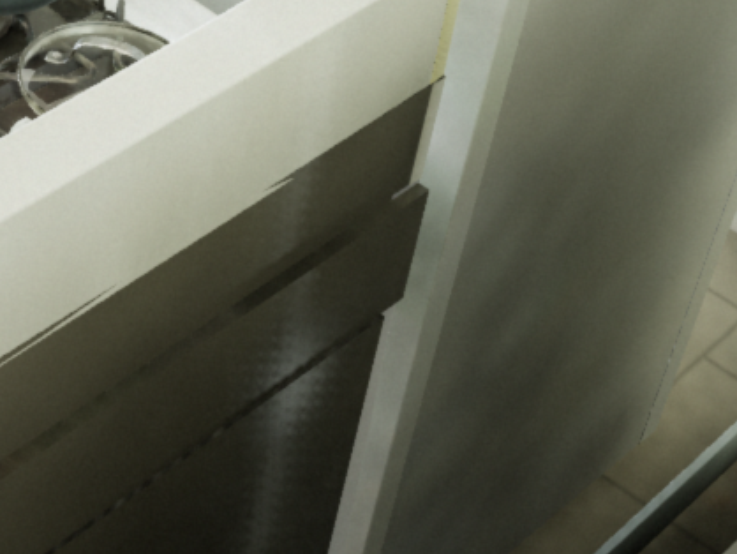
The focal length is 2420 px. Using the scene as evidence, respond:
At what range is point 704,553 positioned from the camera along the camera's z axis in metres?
3.25

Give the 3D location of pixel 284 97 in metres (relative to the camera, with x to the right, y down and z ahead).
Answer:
(-0.070, -0.150, 2.024)

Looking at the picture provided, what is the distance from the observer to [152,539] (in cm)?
225.7

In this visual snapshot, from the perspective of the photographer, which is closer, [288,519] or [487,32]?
[487,32]

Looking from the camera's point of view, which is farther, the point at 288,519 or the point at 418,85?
the point at 288,519

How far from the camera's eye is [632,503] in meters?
3.29

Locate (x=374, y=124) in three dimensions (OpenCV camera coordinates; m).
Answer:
(0.006, -0.138, 2.185)

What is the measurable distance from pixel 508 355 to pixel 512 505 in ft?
1.24

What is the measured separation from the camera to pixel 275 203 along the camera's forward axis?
2.12 metres

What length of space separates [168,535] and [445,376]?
1.468 ft

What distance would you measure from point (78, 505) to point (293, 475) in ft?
1.25

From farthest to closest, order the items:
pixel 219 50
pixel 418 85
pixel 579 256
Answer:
pixel 579 256 > pixel 418 85 > pixel 219 50

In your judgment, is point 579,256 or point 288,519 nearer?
point 288,519

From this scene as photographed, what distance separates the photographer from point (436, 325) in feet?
8.21

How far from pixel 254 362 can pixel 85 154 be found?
1.428 ft

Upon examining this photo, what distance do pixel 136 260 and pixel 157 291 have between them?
0.07 meters

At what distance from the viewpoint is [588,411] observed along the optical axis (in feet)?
10.11

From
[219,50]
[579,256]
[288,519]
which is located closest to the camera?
[219,50]

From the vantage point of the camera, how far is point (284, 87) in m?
2.01

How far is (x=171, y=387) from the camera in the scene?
2122 mm

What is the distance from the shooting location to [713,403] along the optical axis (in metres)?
3.46

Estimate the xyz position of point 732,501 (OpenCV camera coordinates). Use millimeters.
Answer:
(496, 306, 3326)

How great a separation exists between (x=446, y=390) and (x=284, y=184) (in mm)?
589
